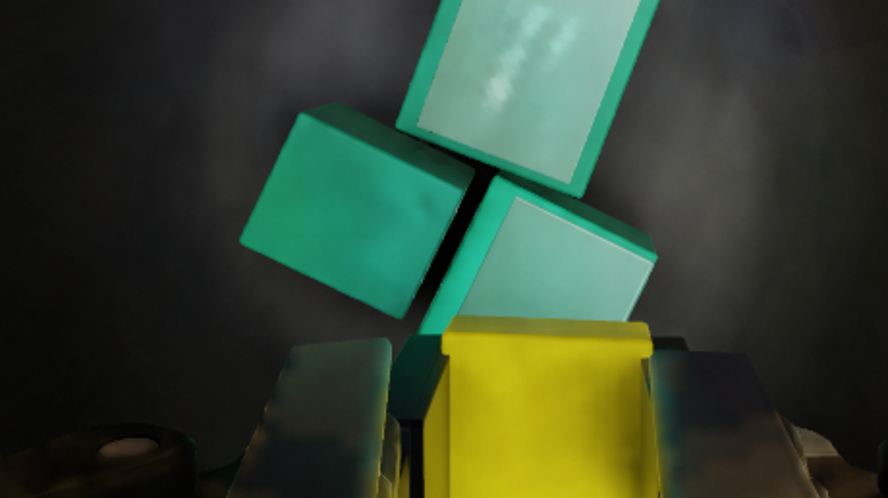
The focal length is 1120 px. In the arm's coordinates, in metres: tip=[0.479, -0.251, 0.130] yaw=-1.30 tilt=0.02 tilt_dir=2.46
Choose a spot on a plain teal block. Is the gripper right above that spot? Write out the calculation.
Plain teal block: at (367, 234)
Spot straight below the gripper: (553, 317)
Gap right in the picture ≈ -0.033 m
Gap up in the picture ≈ 0.017 m
Picture right, in the arm's axes = (cos(yaw), sin(yaw)) = (cos(-1.30), sin(-1.30)) = (0.267, -0.964)
Picture up, in the arm's axes = (-sin(yaw), cos(yaw)) = (0.964, 0.267)
Move = gap right · picture right + gap up · picture up = -0.033 · (0.267, -0.964) + 0.017 · (0.964, 0.267) = (0.008, 0.036) m
Goal = tip + move = (0.479, -0.251) + (0.008, 0.036) = (0.487, -0.215) m
Length of the move = √(0.008² + 0.036²) = 0.037 m
Lined up (within 0.02 m)? 0.037 ≥ 0.02, so no
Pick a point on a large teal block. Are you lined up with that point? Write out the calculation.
Large teal block: at (533, 27)
Spot straight below the gripper: (553, 317)
Gap right in the picture ≈ -0.004 m
Gap up in the picture ≈ 0.053 m
Picture right, in the arm's axes = (cos(yaw), sin(yaw)) = (cos(-1.30), sin(-1.30)) = (0.267, -0.964)
Picture up, in the arm's axes = (-sin(yaw), cos(yaw)) = (0.964, 0.267)
Move = gap right · picture right + gap up · picture up = -0.004 · (0.267, -0.964) + 0.053 · (0.964, 0.267) = (0.050, 0.018) m
Goal = tip + move = (0.479, -0.251) + (0.050, 0.018) = (0.529, -0.233) m
Length of the move = √(0.050² + 0.018²) = 0.053 m
Lined up (within 0.02 m)? 0.053 ≥ 0.02, so no
